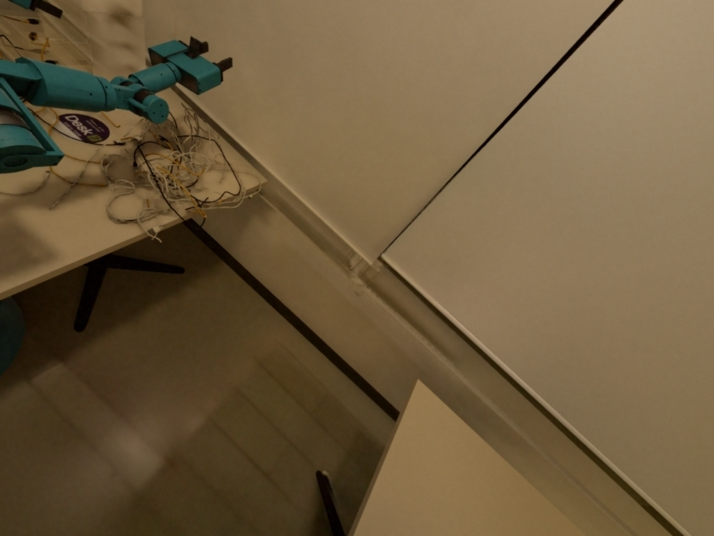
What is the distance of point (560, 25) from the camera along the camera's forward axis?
54.1cm

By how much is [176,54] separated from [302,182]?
0.469m

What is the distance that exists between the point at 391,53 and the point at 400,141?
0.657ft

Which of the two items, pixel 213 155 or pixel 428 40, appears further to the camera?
pixel 213 155

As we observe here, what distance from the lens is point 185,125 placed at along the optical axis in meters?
1.042

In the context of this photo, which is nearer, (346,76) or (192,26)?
(346,76)

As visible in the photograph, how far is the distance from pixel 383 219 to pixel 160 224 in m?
0.658

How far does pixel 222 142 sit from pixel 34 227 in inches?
24.58

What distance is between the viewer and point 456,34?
620mm

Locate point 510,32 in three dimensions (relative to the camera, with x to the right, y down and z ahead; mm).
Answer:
(309, -476, 578)

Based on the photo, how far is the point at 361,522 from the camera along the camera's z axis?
66.7 centimetres

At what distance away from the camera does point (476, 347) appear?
1.077 metres

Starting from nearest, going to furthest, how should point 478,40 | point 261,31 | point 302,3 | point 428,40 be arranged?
1. point 478,40
2. point 428,40
3. point 302,3
4. point 261,31

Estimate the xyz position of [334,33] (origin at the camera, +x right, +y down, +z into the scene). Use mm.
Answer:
(-58, -600, 734)

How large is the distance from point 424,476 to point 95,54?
5.197 ft

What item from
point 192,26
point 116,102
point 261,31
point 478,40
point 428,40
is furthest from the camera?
point 192,26

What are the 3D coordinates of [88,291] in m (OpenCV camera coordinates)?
(-1.156, 0.100, 1.230)

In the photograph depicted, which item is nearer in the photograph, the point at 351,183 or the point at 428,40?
the point at 428,40

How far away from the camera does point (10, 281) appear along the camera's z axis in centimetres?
58.4

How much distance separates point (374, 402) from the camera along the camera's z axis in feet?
5.414

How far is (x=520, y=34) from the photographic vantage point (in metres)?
0.572

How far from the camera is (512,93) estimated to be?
62.6 centimetres

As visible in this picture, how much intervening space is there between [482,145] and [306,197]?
614mm
